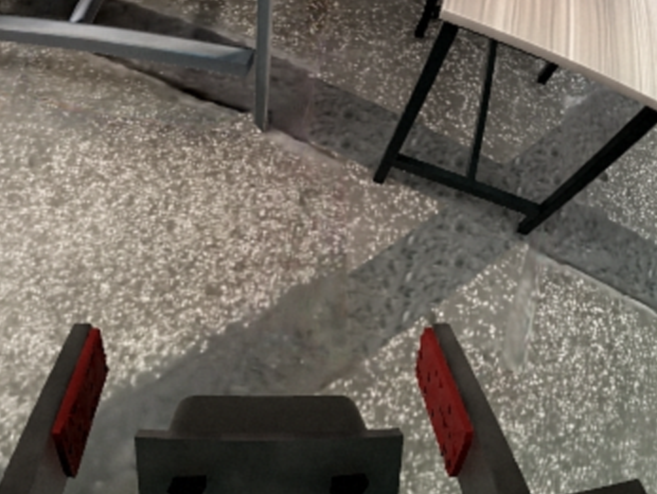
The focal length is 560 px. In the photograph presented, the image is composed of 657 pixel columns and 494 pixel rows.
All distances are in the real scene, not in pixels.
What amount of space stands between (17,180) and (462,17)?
0.74 meters

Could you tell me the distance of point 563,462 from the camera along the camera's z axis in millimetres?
817

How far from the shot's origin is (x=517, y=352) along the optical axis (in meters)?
0.87

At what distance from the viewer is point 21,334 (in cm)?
75.8

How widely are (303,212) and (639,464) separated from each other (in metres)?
0.73

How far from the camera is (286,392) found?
0.80 m

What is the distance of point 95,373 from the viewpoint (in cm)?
13.5

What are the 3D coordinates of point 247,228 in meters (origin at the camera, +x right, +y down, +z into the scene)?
(-0.127, -0.029, 0.868)

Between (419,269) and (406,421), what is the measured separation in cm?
23.7

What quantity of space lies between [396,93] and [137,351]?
628 mm

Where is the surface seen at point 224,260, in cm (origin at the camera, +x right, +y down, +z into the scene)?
(-15.8, 2.1, 84.6)

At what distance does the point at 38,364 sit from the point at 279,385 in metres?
0.36

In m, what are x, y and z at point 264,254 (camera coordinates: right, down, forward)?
(-0.099, 0.012, 0.859)

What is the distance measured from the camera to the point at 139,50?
763 mm

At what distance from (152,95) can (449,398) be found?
0.91m

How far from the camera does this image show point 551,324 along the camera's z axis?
2.922 feet

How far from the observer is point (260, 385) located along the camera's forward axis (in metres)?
0.80

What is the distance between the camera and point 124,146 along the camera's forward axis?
34.70 inches
